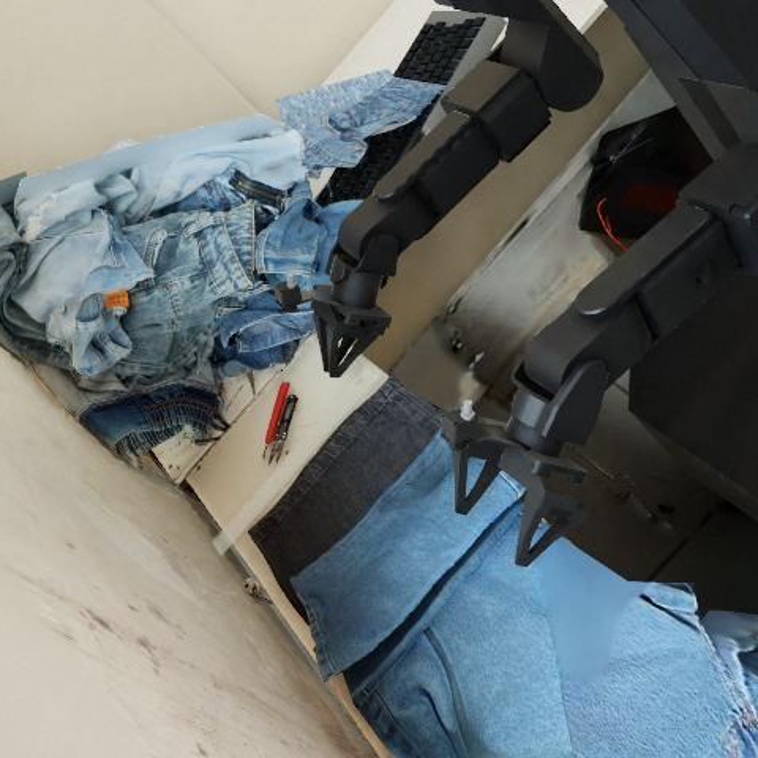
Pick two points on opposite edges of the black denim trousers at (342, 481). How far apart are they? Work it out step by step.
Actual size ≈ 28.3 cm
Edge pixels: (276, 582), (405, 387)
Apparent size = √((405 − 276)² + (582 − 387)²) = 234 px
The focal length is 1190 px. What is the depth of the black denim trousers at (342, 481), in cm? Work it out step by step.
Depth = focal length × actual size / apparent size = 1190 × 28.3 / 234 = 143.9 cm
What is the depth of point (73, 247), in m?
1.587
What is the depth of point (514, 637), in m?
1.151
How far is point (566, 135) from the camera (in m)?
2.312
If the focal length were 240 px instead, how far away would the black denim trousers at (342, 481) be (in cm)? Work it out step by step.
Depth = focal length × actual size / apparent size = 240 × 28.3 / 234 = 29.0 cm
